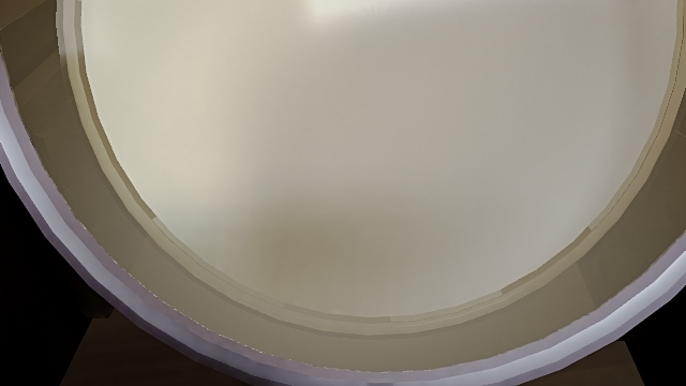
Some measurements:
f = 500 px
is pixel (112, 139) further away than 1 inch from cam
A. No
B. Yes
B.
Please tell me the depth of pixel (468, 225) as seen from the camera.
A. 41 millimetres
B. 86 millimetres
A.
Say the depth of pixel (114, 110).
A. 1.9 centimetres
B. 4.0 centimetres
B.
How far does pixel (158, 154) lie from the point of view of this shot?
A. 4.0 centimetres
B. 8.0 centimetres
A.
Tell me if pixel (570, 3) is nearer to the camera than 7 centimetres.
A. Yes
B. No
A.
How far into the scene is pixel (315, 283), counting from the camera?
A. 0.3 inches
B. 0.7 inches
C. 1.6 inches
C.
